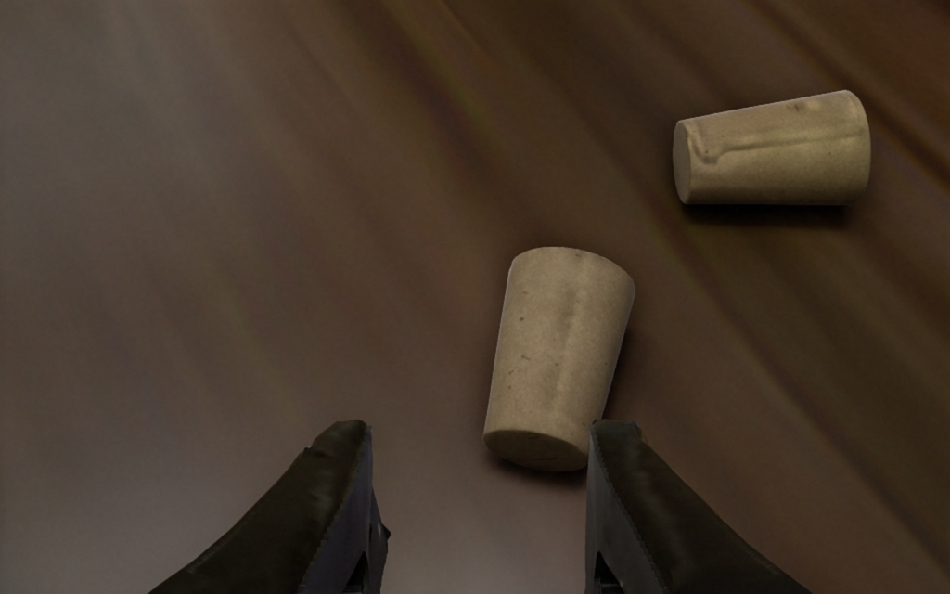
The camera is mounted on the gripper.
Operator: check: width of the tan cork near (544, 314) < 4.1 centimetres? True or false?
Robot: True.
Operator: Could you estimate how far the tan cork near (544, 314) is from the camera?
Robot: ~155 millimetres.
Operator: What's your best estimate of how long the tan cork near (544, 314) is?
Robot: ~35 millimetres.
